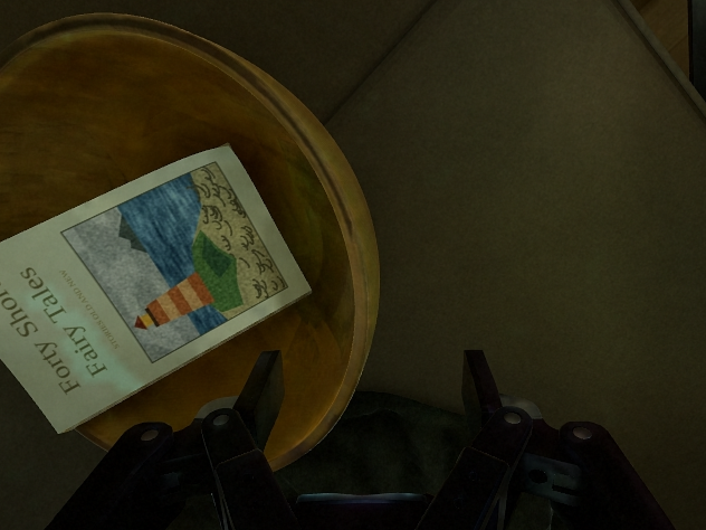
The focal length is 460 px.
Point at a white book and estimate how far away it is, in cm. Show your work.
Location: (36, 295)
Edge pixels: (77, 207), (169, 374)
Size in the image = sqrt((169 - 77)^2 + (374 - 207)^2) = 191 px
Physical size ≈ 12.6 cm
Depth = focal length * physical size / size in the image = 460 * 12.6 / 191 = 30.3 cm
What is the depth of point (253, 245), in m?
0.336
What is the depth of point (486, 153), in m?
0.352
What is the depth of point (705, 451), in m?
0.447
